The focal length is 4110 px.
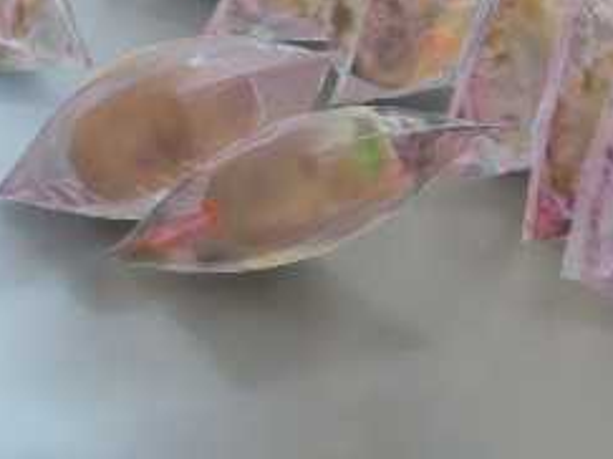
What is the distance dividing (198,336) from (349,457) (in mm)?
65

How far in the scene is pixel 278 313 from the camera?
105.8 cm

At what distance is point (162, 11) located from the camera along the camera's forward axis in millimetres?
1264

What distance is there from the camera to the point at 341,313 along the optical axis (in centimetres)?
106.9

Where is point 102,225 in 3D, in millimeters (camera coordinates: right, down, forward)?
(-53, -1, 1084)

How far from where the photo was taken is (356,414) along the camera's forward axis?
100.9 cm

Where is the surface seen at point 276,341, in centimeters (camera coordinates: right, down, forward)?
(-0.8, 2.8, 104.0)

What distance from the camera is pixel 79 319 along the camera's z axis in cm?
102.1

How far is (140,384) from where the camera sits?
99.3 cm

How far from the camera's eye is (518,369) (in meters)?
1.065

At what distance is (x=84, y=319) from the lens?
102.2cm

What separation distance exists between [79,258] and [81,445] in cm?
11.5

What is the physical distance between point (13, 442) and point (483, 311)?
0.633 ft

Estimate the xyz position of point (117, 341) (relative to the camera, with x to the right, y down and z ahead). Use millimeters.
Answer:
(-46, 28, 1014)

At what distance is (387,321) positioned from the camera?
3.518 feet
